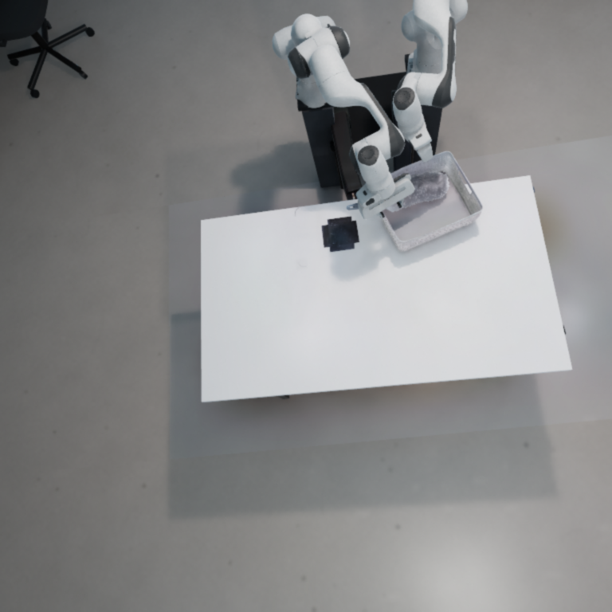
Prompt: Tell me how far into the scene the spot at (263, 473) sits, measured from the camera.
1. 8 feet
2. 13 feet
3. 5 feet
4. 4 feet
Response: 1

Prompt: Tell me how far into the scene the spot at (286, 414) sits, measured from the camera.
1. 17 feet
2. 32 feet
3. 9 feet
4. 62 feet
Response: 3

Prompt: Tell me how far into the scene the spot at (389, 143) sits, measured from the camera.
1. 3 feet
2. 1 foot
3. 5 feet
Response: 3

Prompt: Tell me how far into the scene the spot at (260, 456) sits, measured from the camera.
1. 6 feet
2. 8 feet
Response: 2

